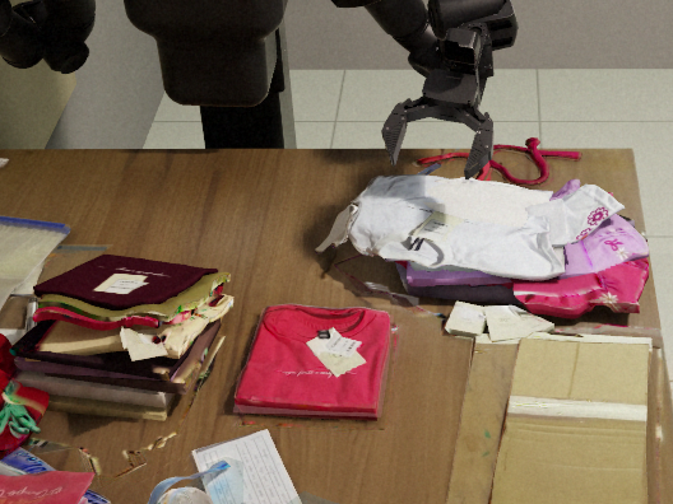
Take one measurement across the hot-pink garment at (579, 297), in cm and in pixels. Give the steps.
True size ≈ 23.6 cm
Edges: (485, 313), (643, 287)
Size in the image = √((643 − 485)² + (313 − 287)²) = 160 px
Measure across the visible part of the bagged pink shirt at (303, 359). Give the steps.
True size ≈ 19.8 cm
Edges: (248, 355), (388, 366)
Size in the image = √((388 − 248)² + (366 − 355)²) = 140 px
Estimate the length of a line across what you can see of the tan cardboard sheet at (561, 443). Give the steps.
True size ≈ 19.0 cm
Edges: (501, 443), (646, 444)
Size in the image = √((646 − 501)² + (444 − 443)²) = 145 px
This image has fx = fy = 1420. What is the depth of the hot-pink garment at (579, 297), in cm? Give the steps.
Distance = focal length × true size / size in the image = 1420 × 23.6 / 160 = 209.4 cm
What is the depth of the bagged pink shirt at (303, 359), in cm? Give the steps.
Distance = focal length × true size / size in the image = 1420 × 19.8 / 140 = 200.8 cm
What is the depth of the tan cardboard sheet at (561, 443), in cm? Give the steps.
Distance = focal length × true size / size in the image = 1420 × 19.0 / 145 = 186.1 cm
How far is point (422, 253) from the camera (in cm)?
211.5
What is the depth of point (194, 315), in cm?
197.6
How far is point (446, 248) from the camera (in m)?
2.122
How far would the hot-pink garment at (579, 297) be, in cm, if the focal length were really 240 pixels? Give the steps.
Distance = focal length × true size / size in the image = 240 × 23.6 / 160 = 35.4 cm
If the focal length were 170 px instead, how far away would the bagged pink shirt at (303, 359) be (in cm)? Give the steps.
Distance = focal length × true size / size in the image = 170 × 19.8 / 140 = 24.0 cm
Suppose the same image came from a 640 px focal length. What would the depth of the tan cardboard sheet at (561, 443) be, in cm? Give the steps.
Distance = focal length × true size / size in the image = 640 × 19.0 / 145 = 83.9 cm
